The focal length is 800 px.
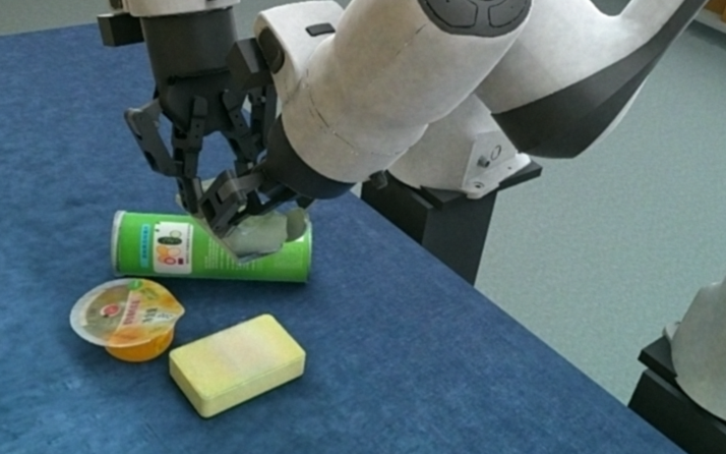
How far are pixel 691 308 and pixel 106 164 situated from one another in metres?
0.745

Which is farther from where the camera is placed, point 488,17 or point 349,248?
point 349,248

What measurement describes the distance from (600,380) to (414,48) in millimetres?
1640

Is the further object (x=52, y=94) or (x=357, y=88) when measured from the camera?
(x=52, y=94)

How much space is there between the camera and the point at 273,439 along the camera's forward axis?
2.383 ft

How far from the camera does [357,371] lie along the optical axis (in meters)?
0.808

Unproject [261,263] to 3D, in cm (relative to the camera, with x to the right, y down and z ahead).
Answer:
(-10.8, 3.9, 86.9)

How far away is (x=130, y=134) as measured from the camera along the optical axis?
1.139 m

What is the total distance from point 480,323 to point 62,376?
43.3 centimetres

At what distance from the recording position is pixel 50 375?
0.763 m

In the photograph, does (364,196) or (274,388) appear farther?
(364,196)

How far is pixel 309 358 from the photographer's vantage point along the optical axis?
0.816 m

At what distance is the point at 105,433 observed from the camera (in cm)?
71.4

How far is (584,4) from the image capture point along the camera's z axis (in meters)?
0.507

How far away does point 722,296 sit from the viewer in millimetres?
786

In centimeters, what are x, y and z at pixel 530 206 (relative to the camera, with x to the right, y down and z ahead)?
(53.3, -6.6, 252.3)

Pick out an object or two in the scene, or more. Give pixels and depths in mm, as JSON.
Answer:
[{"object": "orange jelly cup", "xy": [128, 329], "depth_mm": 769}, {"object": "yellow sponge", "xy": [212, 370], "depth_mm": 748}]

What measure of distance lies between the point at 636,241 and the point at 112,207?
1.834 metres
